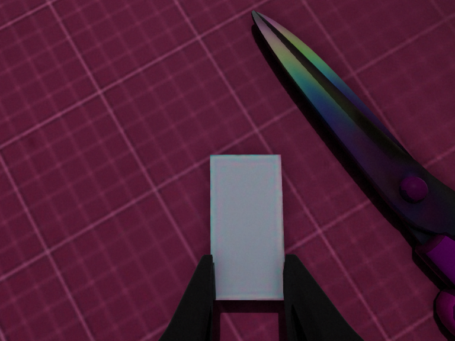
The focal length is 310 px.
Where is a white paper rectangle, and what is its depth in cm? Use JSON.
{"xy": [255, 177], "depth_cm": 11.1}
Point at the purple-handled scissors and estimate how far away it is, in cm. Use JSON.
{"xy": [435, 228], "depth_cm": 11.9}
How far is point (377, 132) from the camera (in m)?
0.126
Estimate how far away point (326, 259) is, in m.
0.127
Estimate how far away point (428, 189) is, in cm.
12.0
